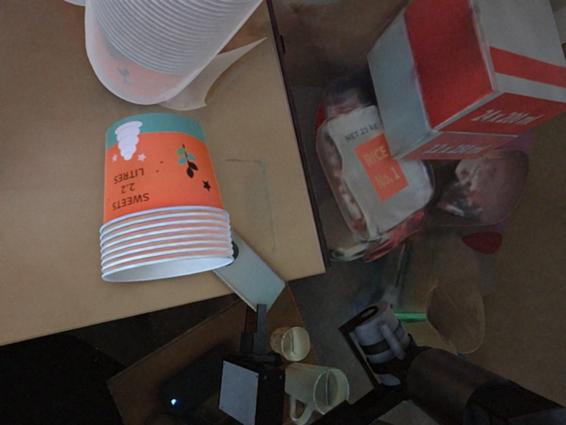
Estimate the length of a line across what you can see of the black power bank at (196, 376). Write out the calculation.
Physical span ≈ 7.4 cm
Endpoints: (186, 362), (208, 393)
Span in pixels = √((208 − 186)² + (393 − 362)²) = 38 px
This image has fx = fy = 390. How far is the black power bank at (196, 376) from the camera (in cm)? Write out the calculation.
Distance = focal length × physical span ÷ span in pixels = 390 × 7.4 ÷ 38 = 75.9 cm
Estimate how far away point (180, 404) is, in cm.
72.7
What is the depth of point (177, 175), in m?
0.471
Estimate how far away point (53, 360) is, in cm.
77.4
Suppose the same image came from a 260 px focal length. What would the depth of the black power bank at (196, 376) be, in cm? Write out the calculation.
Distance = focal length × physical span ÷ span in pixels = 260 × 7.4 ÷ 38 = 50.6 cm
